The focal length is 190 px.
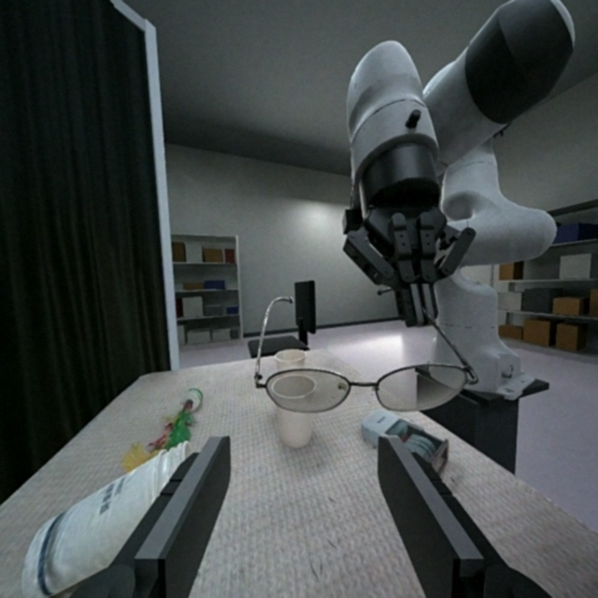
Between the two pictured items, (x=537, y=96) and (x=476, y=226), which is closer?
(x=537, y=96)

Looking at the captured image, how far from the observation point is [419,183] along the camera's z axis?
17.6 cm

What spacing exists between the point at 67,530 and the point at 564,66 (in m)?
0.615

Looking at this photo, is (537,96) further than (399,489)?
Yes

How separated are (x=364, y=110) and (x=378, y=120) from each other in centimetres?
3.9

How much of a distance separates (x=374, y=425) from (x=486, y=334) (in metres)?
0.332

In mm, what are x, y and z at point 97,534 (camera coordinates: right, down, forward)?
(-171, 200, 162)

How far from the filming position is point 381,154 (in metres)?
0.194

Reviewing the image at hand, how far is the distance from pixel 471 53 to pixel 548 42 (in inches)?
2.28

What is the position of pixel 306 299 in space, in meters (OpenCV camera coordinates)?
(0.056, 0.004, 1.530)

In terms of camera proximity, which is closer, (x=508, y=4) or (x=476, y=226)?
(x=508, y=4)

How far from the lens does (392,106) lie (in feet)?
0.634

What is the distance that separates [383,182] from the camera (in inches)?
7.36

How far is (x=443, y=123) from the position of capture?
0.752ft

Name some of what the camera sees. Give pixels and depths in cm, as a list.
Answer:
- eyeglasses (317, 380): 11.2 cm

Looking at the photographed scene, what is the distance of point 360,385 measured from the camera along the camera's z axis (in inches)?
4.40

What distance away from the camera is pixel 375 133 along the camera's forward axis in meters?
0.197

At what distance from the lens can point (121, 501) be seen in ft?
0.576
